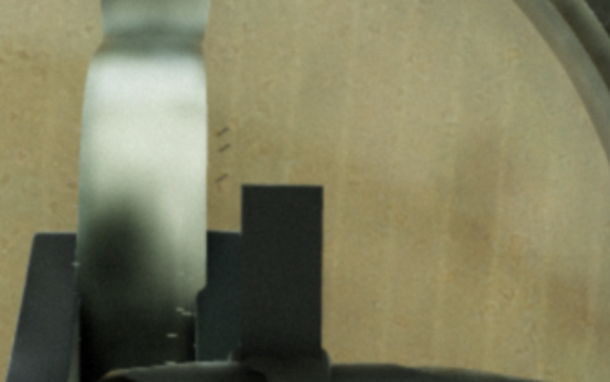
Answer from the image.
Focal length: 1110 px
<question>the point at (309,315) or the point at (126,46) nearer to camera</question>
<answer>The point at (309,315).</answer>
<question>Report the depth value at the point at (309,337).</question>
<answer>Around 0.081 m.</answer>
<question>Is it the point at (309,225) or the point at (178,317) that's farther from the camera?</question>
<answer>The point at (178,317).</answer>
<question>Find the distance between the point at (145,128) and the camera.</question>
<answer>Around 0.132 m.</answer>
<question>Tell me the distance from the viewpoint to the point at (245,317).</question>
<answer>Around 0.081 m.</answer>
